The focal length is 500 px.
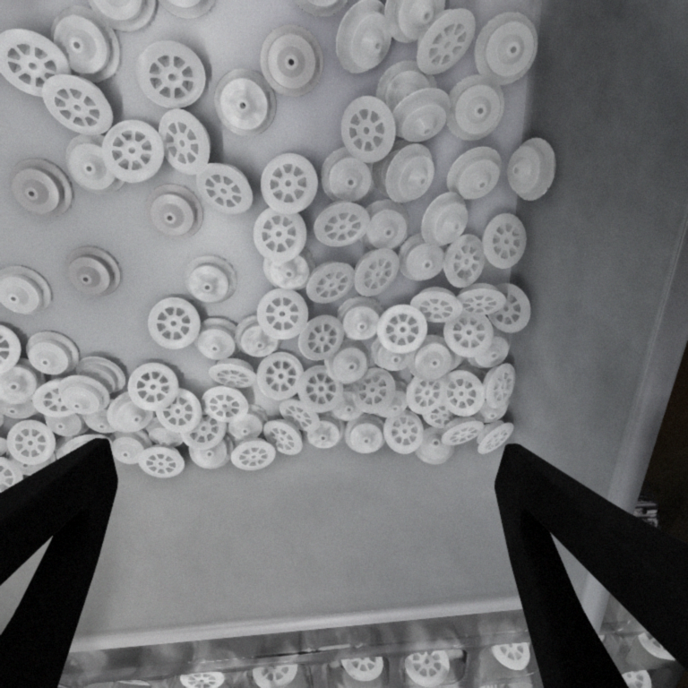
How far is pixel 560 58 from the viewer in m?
0.215

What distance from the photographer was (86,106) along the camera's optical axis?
218mm

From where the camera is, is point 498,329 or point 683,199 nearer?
point 683,199

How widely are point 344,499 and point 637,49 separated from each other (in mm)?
272

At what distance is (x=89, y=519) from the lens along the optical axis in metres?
0.101

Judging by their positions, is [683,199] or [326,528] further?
[326,528]

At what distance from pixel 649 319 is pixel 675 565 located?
132mm

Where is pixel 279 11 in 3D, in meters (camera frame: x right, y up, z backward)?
(-0.028, 0.142, -0.215)

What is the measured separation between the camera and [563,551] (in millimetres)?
271

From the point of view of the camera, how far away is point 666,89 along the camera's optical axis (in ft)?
0.517

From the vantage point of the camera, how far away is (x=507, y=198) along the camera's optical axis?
26.2cm

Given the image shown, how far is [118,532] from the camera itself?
32.3 centimetres

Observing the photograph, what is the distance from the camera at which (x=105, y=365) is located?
0.956 ft

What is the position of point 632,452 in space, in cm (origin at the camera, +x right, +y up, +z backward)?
(11.7, -4.4, -20.5)

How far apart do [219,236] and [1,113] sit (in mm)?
108

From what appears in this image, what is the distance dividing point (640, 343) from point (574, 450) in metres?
0.079

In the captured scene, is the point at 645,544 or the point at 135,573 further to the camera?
the point at 135,573
